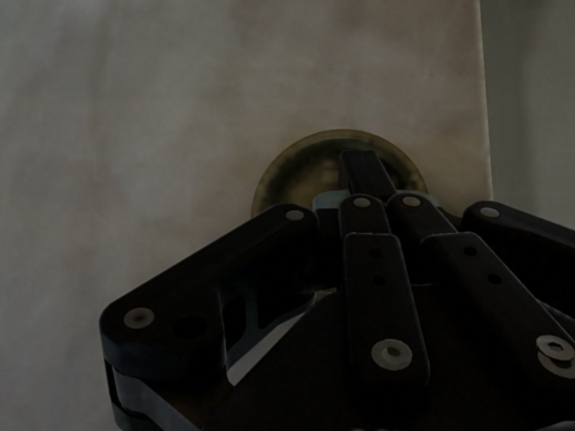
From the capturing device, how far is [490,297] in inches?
3.49

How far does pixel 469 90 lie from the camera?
168 mm

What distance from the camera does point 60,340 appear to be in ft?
0.606

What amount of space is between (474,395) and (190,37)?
0.568ft

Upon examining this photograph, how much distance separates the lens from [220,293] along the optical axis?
0.100 metres

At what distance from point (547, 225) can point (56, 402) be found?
16.9 cm

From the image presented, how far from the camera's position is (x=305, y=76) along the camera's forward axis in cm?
18.4

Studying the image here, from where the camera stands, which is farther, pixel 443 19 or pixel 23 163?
pixel 23 163

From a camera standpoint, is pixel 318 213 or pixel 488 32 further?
pixel 488 32

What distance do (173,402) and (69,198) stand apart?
0.137 metres

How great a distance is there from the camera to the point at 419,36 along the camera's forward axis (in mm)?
176

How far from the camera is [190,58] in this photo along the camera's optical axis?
198 mm

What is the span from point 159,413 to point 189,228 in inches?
3.89

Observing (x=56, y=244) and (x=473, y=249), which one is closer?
(x=473, y=249)

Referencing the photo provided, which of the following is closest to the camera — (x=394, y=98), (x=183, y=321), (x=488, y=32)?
(x=183, y=321)

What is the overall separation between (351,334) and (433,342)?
0.016 meters

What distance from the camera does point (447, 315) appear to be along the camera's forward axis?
0.094m

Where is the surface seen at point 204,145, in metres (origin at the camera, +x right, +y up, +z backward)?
(-0.032, 0.027, -0.188)

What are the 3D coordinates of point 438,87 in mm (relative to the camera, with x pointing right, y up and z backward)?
(53, 45, -171)

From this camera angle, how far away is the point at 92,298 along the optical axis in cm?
18.5

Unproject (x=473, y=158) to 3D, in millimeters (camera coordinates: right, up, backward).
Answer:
(61, 19, -163)

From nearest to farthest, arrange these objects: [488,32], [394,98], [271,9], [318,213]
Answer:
1. [318,213]
2. [394,98]
3. [271,9]
4. [488,32]

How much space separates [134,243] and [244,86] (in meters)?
0.073
